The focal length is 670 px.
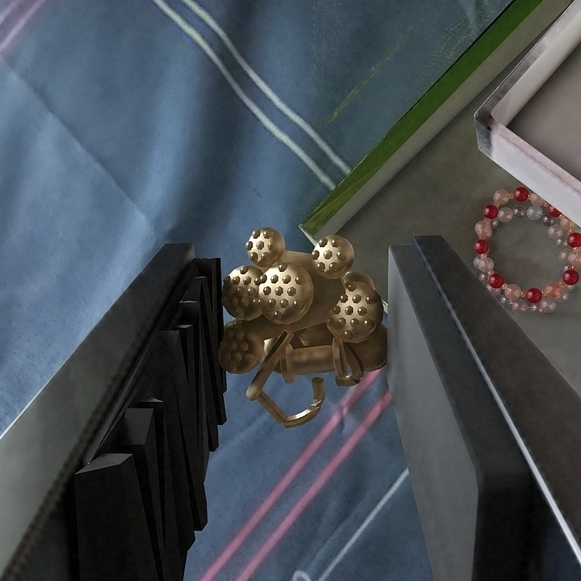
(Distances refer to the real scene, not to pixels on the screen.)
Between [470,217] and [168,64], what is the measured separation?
20.7 cm

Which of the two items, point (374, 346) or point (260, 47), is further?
point (260, 47)

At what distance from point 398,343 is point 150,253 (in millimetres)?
321

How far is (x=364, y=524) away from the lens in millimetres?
345

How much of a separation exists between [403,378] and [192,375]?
0.02 m

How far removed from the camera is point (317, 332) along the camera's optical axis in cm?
8.8

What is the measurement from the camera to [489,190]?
1.194 ft

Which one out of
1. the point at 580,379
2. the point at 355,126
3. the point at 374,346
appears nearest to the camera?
the point at 374,346

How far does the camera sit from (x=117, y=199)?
403 mm

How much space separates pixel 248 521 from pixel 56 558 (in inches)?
13.19

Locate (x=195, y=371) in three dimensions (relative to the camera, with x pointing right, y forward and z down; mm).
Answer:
(-10, 66, 8)

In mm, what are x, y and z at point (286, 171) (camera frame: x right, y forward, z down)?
(-2, 384, -68)

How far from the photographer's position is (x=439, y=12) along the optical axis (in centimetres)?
39.4

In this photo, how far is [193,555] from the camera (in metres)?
0.36

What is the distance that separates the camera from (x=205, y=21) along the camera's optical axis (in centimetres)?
40.5

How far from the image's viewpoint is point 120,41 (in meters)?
0.42

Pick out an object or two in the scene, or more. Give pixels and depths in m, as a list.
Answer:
- bead bracelet (506,212): 0.350 m

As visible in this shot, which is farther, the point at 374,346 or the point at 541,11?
the point at 541,11
